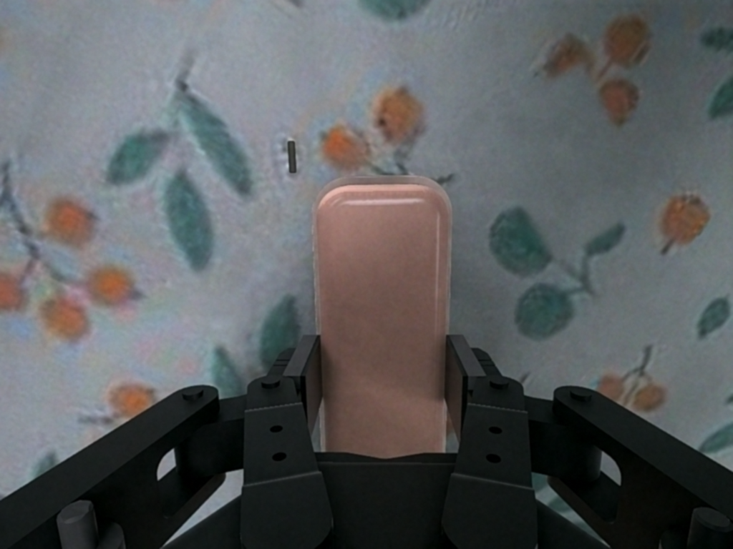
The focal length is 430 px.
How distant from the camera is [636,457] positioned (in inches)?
3.24

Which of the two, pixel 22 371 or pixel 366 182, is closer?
pixel 366 182

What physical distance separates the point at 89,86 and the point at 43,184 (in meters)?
0.04

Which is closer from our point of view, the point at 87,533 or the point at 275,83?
the point at 87,533

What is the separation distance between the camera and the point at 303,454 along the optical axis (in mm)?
75

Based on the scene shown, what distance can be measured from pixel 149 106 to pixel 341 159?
7.9cm

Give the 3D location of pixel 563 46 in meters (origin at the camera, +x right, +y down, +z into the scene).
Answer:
(0.083, -0.096, 0.182)

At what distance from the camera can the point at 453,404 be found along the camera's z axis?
0.13m

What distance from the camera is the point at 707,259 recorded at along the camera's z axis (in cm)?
21.8

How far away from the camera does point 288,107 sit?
0.18 meters

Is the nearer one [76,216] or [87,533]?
[87,533]

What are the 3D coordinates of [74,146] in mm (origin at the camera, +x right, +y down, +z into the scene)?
(-118, -52, 175)

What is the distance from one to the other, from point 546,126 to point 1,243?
9.44 inches

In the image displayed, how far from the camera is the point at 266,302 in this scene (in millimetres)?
202

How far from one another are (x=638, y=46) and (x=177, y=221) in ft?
0.70

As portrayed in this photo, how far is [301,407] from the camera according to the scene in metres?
0.09

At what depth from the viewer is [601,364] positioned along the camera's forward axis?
0.23m
